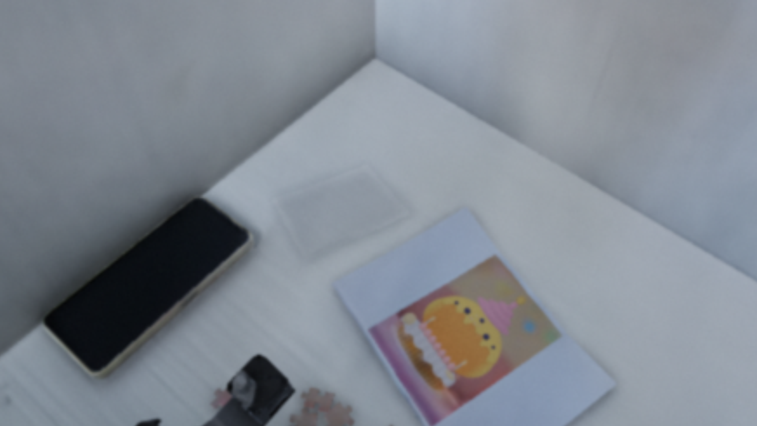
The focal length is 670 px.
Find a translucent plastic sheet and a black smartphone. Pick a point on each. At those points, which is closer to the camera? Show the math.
Translucent plastic sheet: at (329, 221), depth ≈ 63.6 cm
Black smartphone: at (138, 280), depth ≈ 57.2 cm
Depths: 57.2 < 63.6
Closer to the camera: black smartphone
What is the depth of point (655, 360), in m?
0.573
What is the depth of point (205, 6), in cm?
53.0
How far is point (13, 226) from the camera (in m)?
0.482
